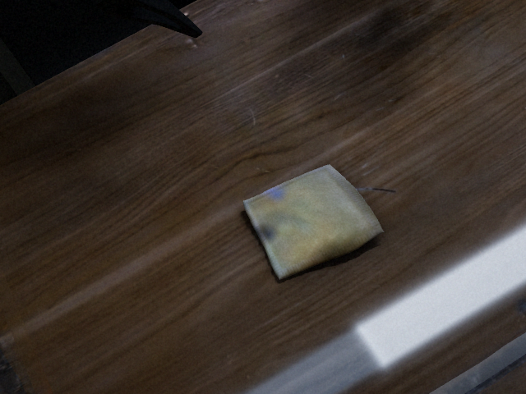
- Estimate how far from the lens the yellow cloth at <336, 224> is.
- By my estimate, the yellow cloth at <336, 224> is 1.3 meters from the camera.
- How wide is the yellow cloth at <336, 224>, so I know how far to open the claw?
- A grasp on the yellow cloth at <336, 224> requires a jaw opening of about 0.1 meters.
